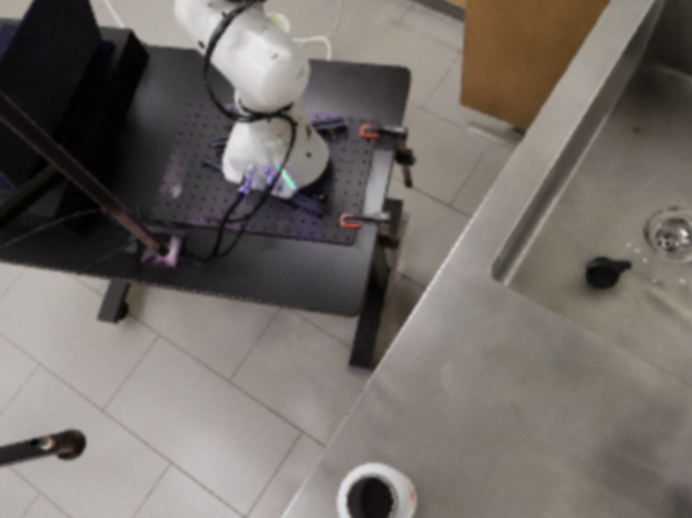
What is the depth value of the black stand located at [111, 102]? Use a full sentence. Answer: In camera coordinates, the black stand located at [111, 102] has a depth of 132 cm.
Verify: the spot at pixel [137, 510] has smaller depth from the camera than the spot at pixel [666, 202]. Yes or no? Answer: No
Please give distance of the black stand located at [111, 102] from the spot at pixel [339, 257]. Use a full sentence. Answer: The 3D distance between the black stand located at [111, 102] and the spot at pixel [339, 257] comes to 64 cm.
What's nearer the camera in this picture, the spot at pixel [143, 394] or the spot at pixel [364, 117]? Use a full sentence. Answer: From the camera's viewpoint, the closer of the spot at pixel [143, 394] and the spot at pixel [364, 117] is the spot at pixel [364, 117].
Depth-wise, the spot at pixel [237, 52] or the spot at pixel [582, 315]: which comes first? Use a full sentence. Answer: Checking the spot at pixel [237, 52] against the spot at pixel [582, 315], the one with less depth is the spot at pixel [237, 52].
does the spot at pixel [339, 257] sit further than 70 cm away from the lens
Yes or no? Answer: Yes
